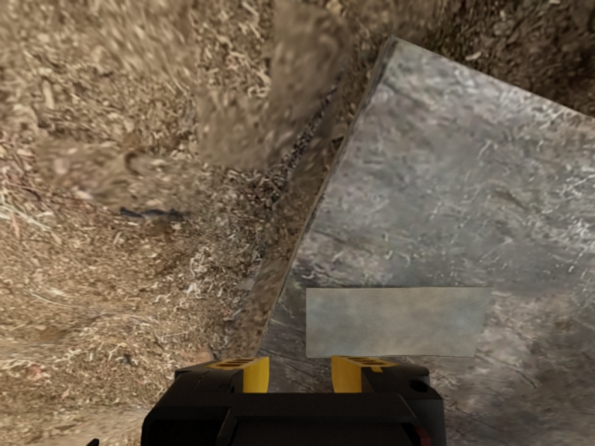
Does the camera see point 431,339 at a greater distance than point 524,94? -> yes
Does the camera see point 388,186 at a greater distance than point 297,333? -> no
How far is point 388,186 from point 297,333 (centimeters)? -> 13.9 cm
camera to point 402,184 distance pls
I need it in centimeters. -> 14.3 cm
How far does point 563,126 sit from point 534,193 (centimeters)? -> 4.4 cm
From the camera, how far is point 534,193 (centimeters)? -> 14.4 cm
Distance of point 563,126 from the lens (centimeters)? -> 13.3 cm
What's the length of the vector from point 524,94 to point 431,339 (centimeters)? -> 18.7 cm
